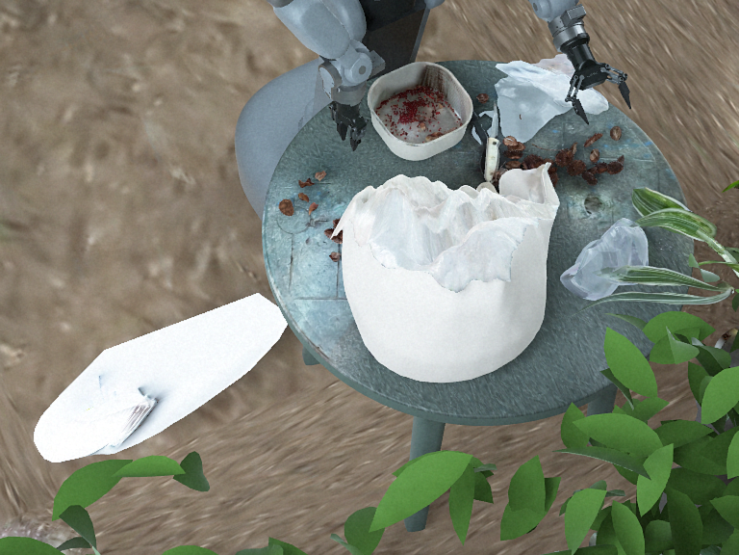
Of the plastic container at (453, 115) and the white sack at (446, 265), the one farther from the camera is the plastic container.
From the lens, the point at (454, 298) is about 12.1 ft away.
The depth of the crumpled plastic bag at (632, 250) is 13.0 ft.
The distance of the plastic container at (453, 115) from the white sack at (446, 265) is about 2.3 ft.
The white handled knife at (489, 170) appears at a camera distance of 13.8 ft.
